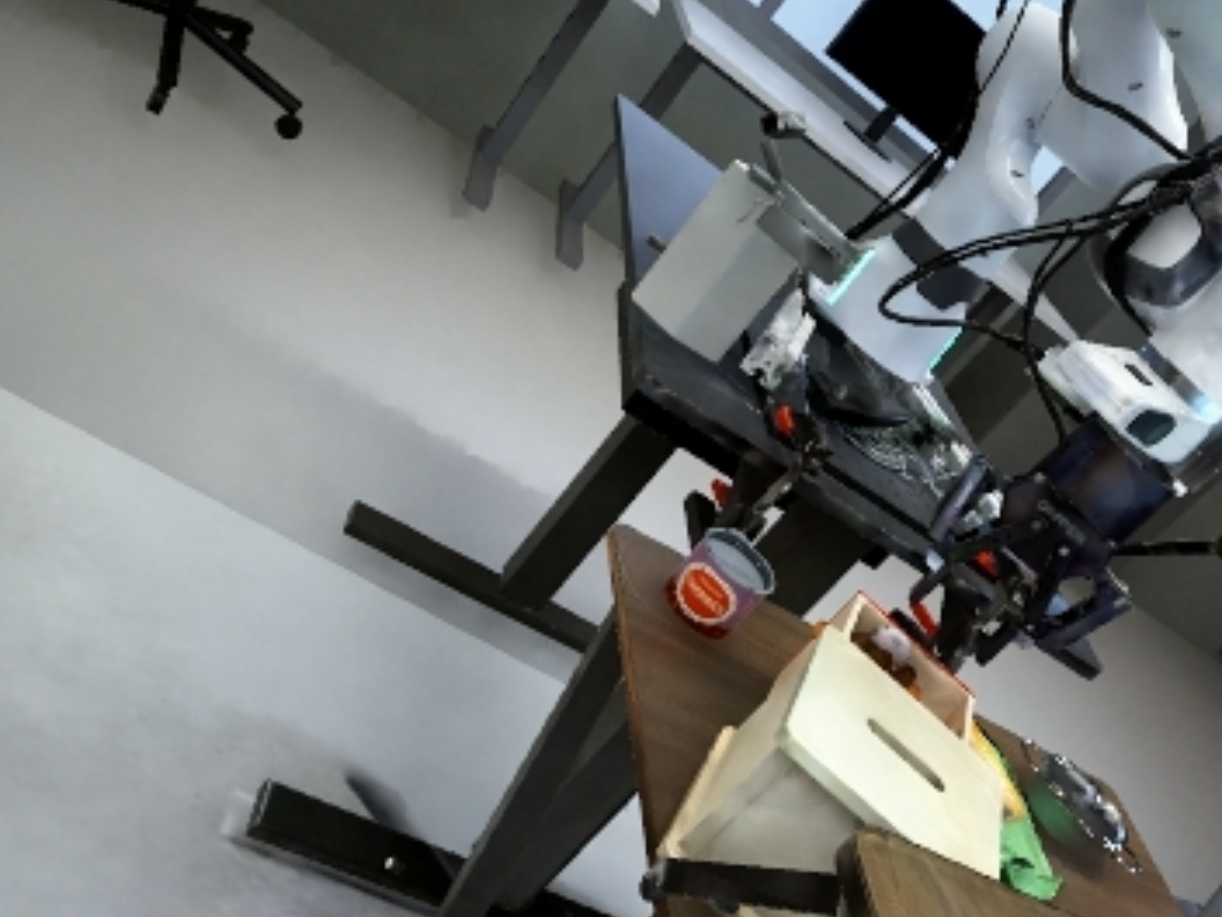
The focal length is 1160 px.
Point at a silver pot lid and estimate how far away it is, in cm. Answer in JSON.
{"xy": [1074, 786], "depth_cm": 102.6}
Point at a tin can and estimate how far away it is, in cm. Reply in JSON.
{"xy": [720, 592], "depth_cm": 83.2}
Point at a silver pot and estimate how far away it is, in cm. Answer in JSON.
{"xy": [1036, 786], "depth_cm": 101.9}
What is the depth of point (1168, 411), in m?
0.663
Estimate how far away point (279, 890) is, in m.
1.321
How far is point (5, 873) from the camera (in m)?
1.136
